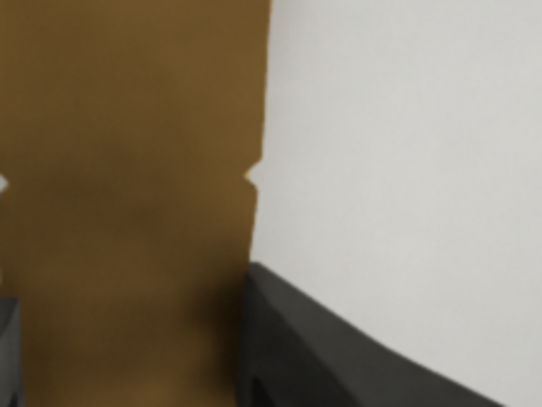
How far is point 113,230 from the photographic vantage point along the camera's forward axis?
0.09 metres

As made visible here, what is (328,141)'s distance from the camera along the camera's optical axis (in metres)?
0.13

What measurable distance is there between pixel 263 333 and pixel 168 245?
15 millimetres

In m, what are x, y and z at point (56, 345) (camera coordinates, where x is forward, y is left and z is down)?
(0.095, 0.026, 0.017)

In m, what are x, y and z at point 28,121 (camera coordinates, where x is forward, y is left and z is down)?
(0.080, 0.025, -0.008)

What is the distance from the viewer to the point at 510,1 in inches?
4.86

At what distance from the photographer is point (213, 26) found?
0.264 ft

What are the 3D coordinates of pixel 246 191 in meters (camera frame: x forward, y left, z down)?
(0.091, 0.003, -0.002)

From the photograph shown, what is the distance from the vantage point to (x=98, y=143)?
0.08 meters

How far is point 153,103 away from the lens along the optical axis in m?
0.08

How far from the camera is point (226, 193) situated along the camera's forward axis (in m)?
0.09

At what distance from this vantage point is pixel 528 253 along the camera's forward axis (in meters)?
0.15

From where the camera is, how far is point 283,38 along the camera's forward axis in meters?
0.12
